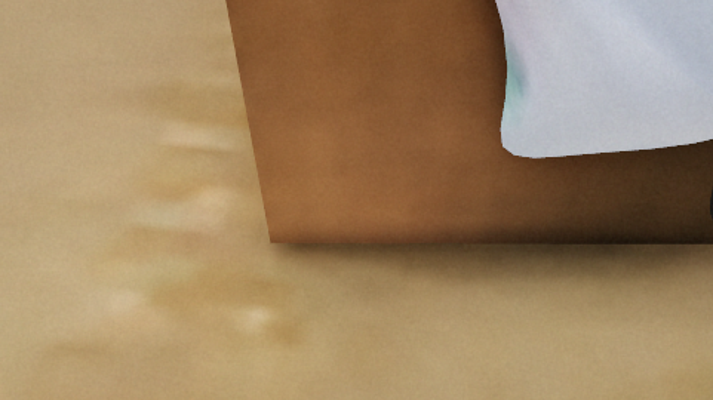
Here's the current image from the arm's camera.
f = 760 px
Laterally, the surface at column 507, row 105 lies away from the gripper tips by 3 cm to the right.
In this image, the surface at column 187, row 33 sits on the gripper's left.
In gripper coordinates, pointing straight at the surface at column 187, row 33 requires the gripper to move down.
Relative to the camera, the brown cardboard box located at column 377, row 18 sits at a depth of 13 cm.
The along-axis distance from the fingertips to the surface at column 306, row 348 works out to 4 cm.
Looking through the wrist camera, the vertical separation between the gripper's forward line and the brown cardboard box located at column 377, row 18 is 1 cm up.
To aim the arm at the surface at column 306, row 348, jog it 1 cm to the left and 6 cm down.
